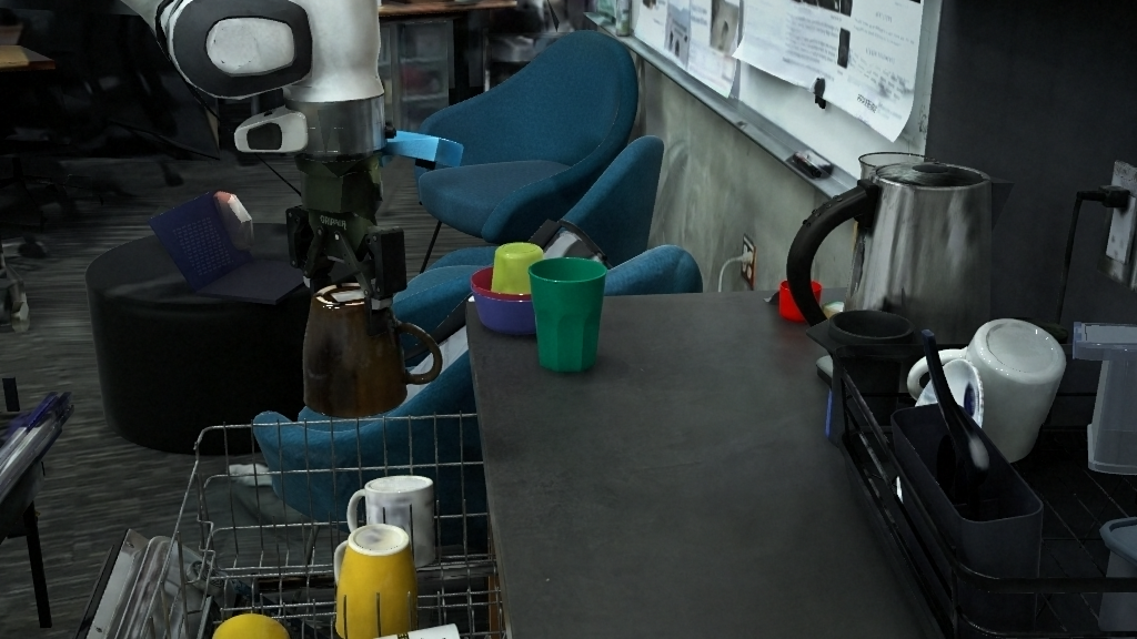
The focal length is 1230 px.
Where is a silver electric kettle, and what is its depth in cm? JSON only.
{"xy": [935, 271], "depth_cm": 120.4}
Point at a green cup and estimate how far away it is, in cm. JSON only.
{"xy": [567, 347], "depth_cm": 134.9}
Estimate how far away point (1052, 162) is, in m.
1.295
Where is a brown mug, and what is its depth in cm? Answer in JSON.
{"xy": [340, 372], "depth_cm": 113.1}
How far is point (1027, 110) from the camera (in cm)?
134.1
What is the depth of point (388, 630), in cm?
127.4
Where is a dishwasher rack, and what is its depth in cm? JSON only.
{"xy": [287, 579], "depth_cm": 153.2}
